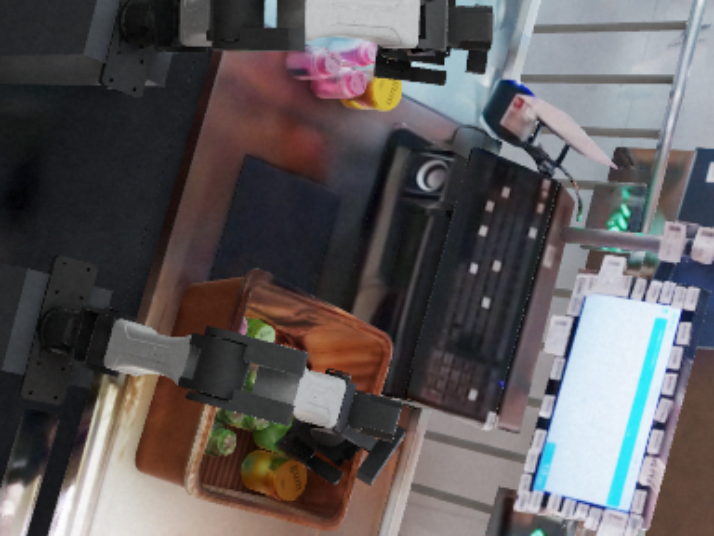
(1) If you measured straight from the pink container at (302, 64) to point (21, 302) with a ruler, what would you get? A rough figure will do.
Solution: approximately 0.6 metres
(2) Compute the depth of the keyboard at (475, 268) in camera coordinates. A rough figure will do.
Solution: approximately 2.2 metres
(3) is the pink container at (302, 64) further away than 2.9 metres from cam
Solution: no
